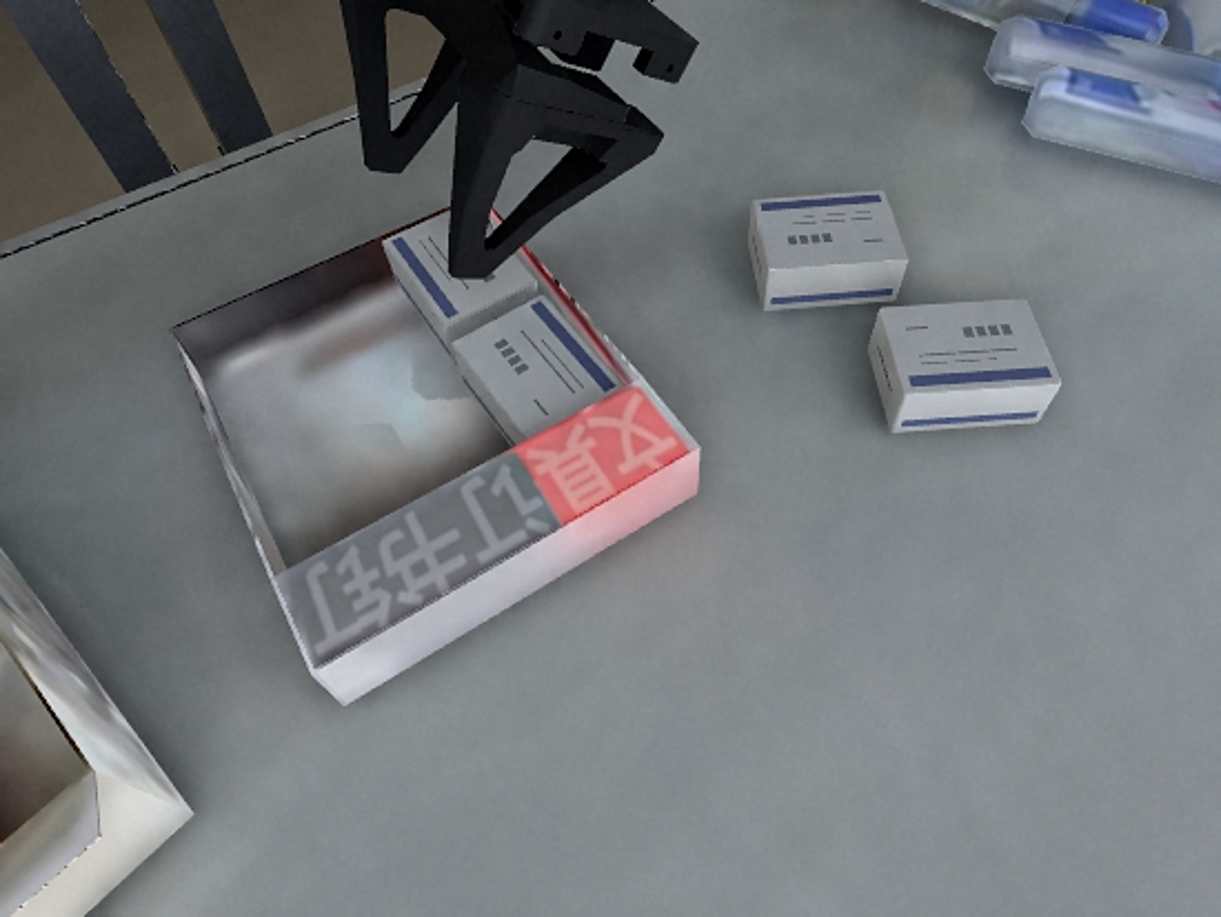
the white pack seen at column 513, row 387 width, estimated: 1.8 inches
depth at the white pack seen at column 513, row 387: 11.7 inches
